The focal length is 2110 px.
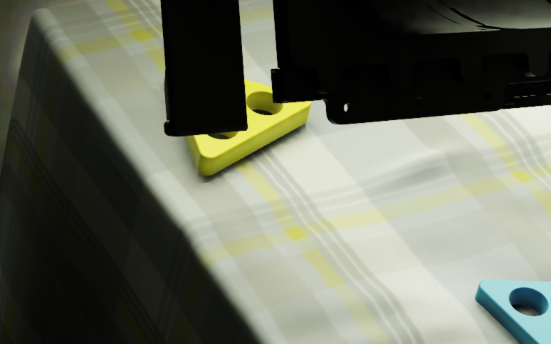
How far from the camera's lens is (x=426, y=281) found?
681 millimetres

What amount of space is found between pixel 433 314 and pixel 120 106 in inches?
5.40

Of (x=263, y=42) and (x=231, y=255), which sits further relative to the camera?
(x=263, y=42)

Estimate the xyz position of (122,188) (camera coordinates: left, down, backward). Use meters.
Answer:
(0.052, 0.006, -0.718)

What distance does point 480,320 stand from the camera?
668 mm

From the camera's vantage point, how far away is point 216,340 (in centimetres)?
67.9

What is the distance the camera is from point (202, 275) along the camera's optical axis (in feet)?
2.228

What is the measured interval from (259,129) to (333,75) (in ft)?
0.581

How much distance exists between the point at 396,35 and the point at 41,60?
243 millimetres

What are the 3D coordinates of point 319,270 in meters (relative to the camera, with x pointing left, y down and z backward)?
(-0.014, 0.032, -0.678)

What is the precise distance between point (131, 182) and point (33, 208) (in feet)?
0.283

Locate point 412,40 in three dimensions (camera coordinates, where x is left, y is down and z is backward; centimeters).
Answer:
(-3.5, -3.4, -54.6)

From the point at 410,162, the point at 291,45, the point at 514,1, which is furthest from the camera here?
the point at 410,162

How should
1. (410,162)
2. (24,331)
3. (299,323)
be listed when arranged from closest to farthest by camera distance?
(299,323)
(410,162)
(24,331)

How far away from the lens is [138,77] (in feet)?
2.429

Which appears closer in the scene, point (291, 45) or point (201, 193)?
point (291, 45)

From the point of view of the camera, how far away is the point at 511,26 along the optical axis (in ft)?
1.594

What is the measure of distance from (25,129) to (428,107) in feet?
0.868

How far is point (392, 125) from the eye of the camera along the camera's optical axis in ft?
2.438

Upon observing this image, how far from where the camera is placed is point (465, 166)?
729mm

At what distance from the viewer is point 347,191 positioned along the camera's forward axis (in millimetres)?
712

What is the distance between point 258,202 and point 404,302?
64 millimetres

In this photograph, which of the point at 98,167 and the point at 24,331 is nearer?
the point at 98,167
